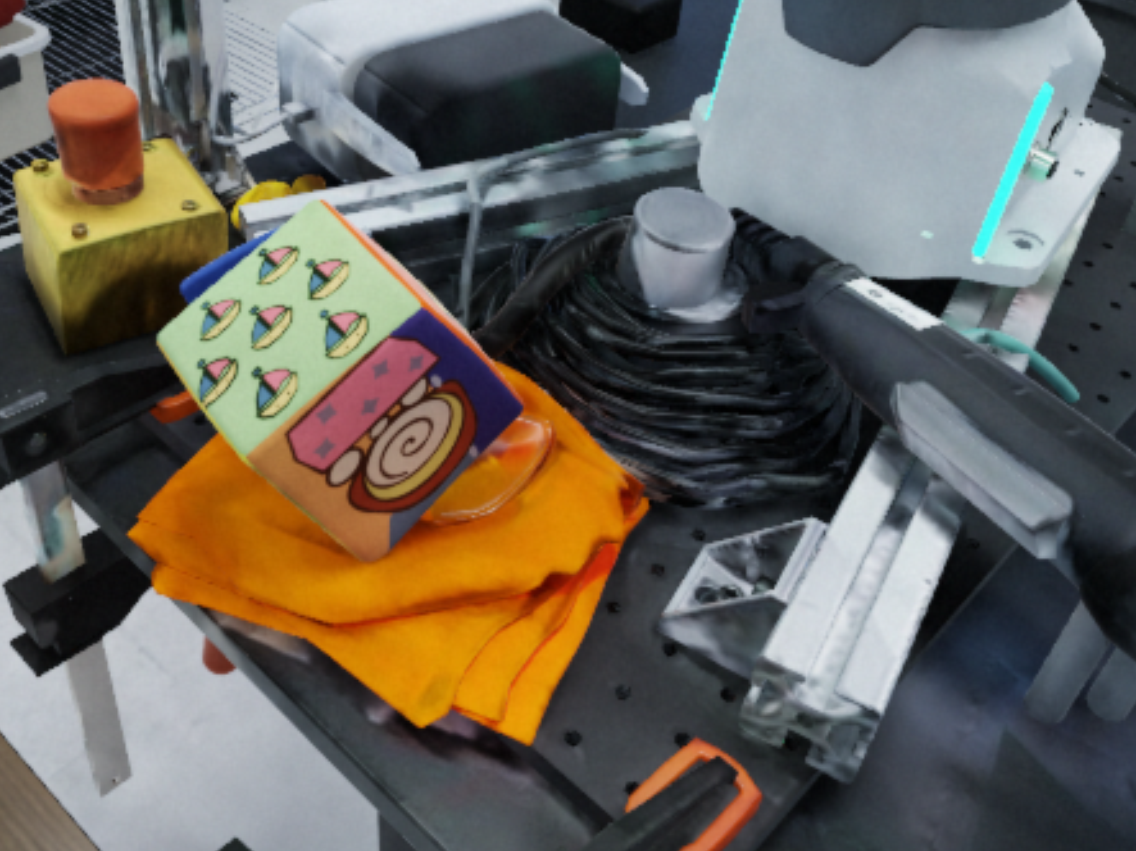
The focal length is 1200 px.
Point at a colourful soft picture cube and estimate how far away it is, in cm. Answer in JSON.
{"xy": [293, 347], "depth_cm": 37.7}
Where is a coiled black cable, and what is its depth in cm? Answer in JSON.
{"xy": [570, 265], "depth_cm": 48.4}
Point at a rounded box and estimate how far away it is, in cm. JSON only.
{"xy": [409, 90], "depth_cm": 57.9}
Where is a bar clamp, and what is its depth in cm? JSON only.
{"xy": [78, 570], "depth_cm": 49.9}
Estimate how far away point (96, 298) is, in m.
0.52
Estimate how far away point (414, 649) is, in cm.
39.7
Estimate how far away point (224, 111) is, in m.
0.62
